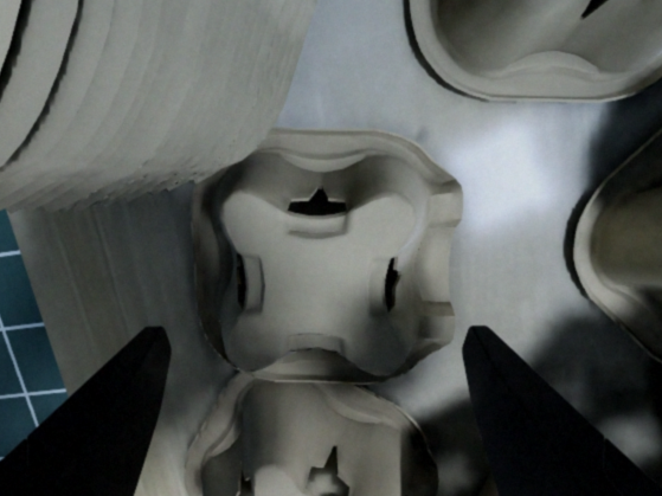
* **spatial distance the surface at <386, 233> to the beige pulp cup carrier at pixel <340, 319>:** 3.1cm.
* **distance from the surface at <391, 388> to the surface at <570, 218>:** 10.8cm.
* **measured distance the surface at <532, 197> to the surface at <302, 304>:** 10.8cm.
* **camera depth of the beige pulp cup carrier at pixel <340, 319>:** 13.2cm.
* **measured distance the surface at <524, 292> to the surface at <293, 442>:** 11.7cm.
* **far object the surface at <532, 197> vs the surface at <386, 233>:** The surface at <532, 197>.
* **more remote of the surface at <302, 304> and the surface at <524, 292>:** The surface at <524, 292>.
* **lens-to-surface at <391, 388> distance:** 19.3cm.
